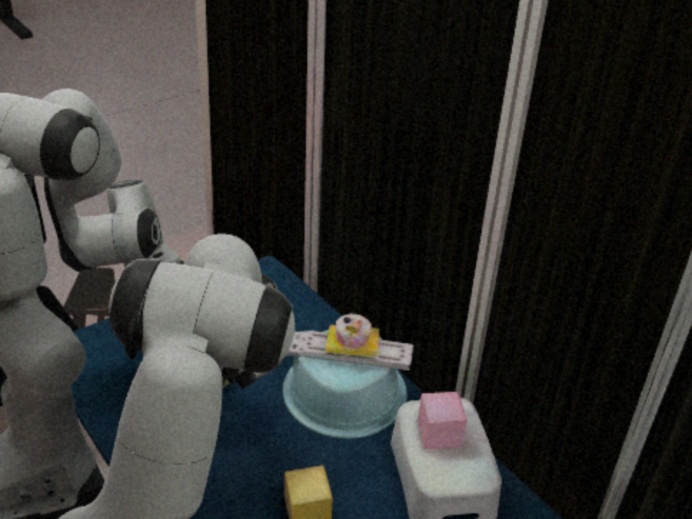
[INFO] depth to the yellow cube at column 308, row 501 (metres): 1.40
[INFO] the white slotted rail at column 392, row 358 distance from lens (metres): 1.62
[INFO] the light blue upturned basin at column 376, row 393 observed depth (metres): 1.60
[INFO] estimated depth of the pink cube at column 433, row 418 (metres): 1.44
[INFO] farther from viewpoint the white upturned box at column 428, row 485 vs point column 210, row 423: white upturned box at column 428, row 485
[INFO] depth of point column 75, row 129 (metres): 1.13
